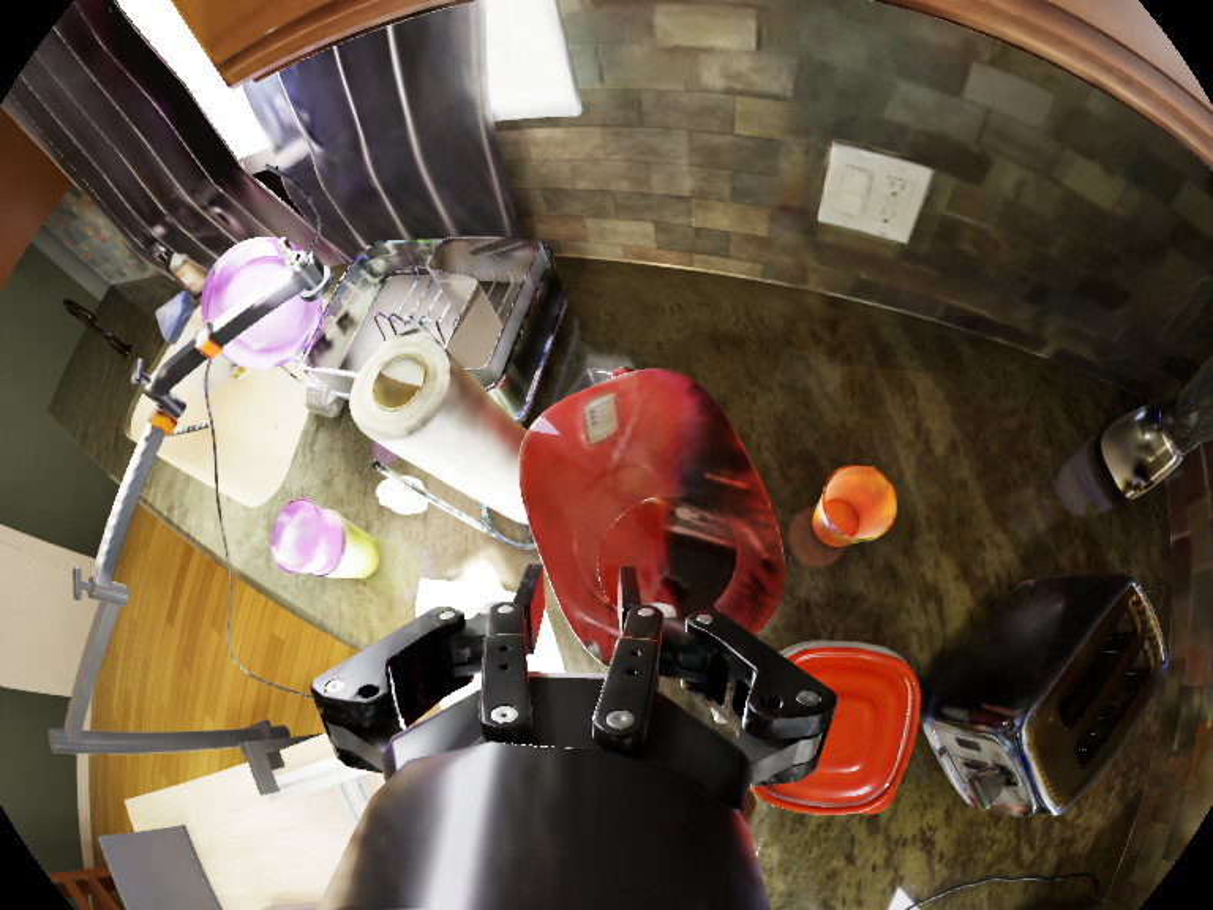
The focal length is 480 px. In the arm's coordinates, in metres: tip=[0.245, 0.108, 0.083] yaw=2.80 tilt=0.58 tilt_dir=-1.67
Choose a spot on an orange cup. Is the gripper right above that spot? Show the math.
Orange cup: at (872, 500)
Going straight down, the gripper lands at: (603, 598)
Offset right in the image ~ 0.253 m
Offset up in the image ~ 0.105 m
Image right, in the arm's axes = (cos(yaw), sin(yaw)) = (cos(2.80), sin(2.80)) = (-0.942, 0.335)
Image up, in the arm's axes = (-sin(yaw), cos(yaw)) = (-0.335, -0.942)
Move = offset right * image right + offset up * image up = 0.253 * (-0.942, 0.335) + 0.105 * (-0.335, -0.942) = (-0.274, -0.014) m
Goal = tip + move = (0.245, 0.108) + (-0.274, -0.014) = (-0.029, 0.094) m
Length of the move = sqrt((-0.274)**2 + (-0.014)**2) = 0.274 m
Lined up (within 0.02 m)? 0.274 >= 0.02, so no
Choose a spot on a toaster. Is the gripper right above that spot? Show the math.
Toaster: at (1062, 670)
Going straight down, the gripper lands at: (603, 598)
Offset right in the image ~ 0.366 m
Offset up in the image ~ -0.095 m
Image right, in the arm's axes = (cos(yaw), sin(yaw)) = (cos(2.80), sin(2.80)) = (-0.942, 0.335)
Image up, in the arm's axes = (-sin(yaw), cos(yaw)) = (-0.335, -0.942)
Move = offset right * image right + offset up * image up = 0.366 * (-0.942, 0.335) + (-0.095) * (-0.335, -0.942) = (-0.313, 0.212) m
Goal = tip + move = (0.245, 0.108) + (-0.313, 0.212) = (-0.068, 0.320) m
Length of the move = sqrt((-0.313)**2 + 0.212**2) = 0.378 m
Lined up (within 0.02 m)? 0.378 >= 0.02, so no
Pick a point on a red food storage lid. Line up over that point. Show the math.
Red food storage lid: at (852, 672)
Going straight down, the gripper lands at: (603, 598)
Offset right in the image ~ 0.196 m
Offset up in the image ~ -0.066 m
Image right, in the arm's axes = (cos(yaw), sin(yaw)) = (cos(2.80), sin(2.80)) = (-0.942, 0.335)
Image up, in the arm's axes = (-sin(yaw), cos(yaw)) = (-0.335, -0.942)
Move = offset right * image right + offset up * image up = 0.196 * (-0.942, 0.335) + (-0.066) * (-0.335, -0.942) = (-0.163, 0.128) m
Goal = tip + move = (0.245, 0.108) + (-0.163, 0.128) = (0.082, 0.236) m
Length of the move = sqrt((-0.163)**2 + 0.128**2) = 0.207 m
Already lined up (within 0.02 m)? 0.207 >= 0.02, so no
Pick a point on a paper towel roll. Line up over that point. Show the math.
Paper towel roll: at (405, 383)
Going straight down, the gripper lands at: (603, 598)
Offset right in the image ~ -0.149 m
Offset up in the image ~ 0.150 m
Image right, in the arm's axes = (cos(yaw), sin(yaw)) = (cos(2.80), sin(2.80)) = (-0.942, 0.335)
Image up, in the arm's axes = (-sin(yaw), cos(yaw)) = (-0.335, -0.942)
Move = offset right * image right + offset up * image up = -0.149 * (-0.942, 0.335) + 0.150 * (-0.335, -0.942) = (0.090, -0.191) m
Goal = tip + move = (0.245, 0.108) + (0.090, -0.191) = (0.335, -0.083) m
Length of the move = sqrt(0.090**2 + (-0.191)**2) = 0.211 m
Already lined up (within 0.02 m)? 0.211 >= 0.02, so no
